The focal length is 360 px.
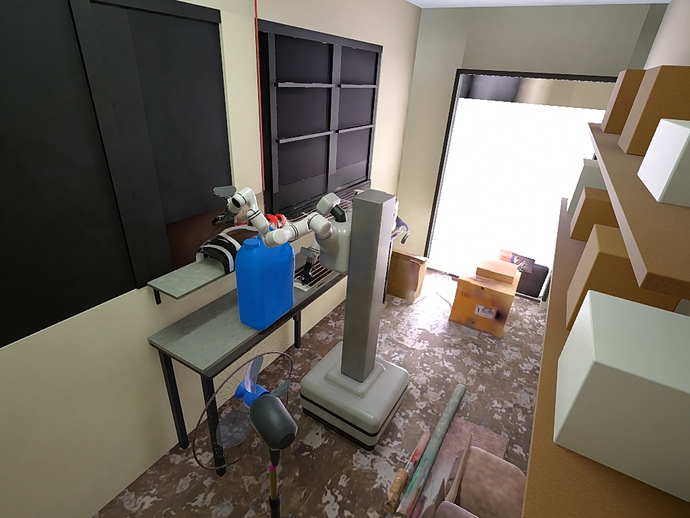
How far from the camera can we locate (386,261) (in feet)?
6.293

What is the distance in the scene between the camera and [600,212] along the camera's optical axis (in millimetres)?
1570

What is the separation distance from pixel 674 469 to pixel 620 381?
178mm

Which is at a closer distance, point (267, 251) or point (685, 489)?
point (685, 489)

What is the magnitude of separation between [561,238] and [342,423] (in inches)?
60.79

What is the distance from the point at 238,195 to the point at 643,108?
1357 mm

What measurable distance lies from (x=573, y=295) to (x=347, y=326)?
47.73 inches

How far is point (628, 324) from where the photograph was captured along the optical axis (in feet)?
2.303

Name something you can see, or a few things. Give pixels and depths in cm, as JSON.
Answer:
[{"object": "stand fan", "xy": [281, 436], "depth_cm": 110.8}, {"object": "blue plastic jerry can", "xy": [255, 279], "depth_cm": 167.8}, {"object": "cardboard box", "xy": [477, 311], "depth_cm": 320.4}, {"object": "flat carton", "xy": [503, 270], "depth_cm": 320.5}]

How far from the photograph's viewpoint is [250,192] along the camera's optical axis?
147.5cm

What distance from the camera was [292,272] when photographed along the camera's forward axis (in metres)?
1.891

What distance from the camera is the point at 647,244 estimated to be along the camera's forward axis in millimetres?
442

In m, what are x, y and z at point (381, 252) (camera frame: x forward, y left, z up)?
(1.824, -0.186, 0.032)

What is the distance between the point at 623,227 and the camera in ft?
1.727

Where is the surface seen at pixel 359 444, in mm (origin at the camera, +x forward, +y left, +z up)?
(2128, -86, -1092)

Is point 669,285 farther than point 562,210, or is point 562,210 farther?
point 562,210

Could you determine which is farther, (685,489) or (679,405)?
(685,489)

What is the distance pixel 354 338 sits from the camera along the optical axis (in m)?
2.058
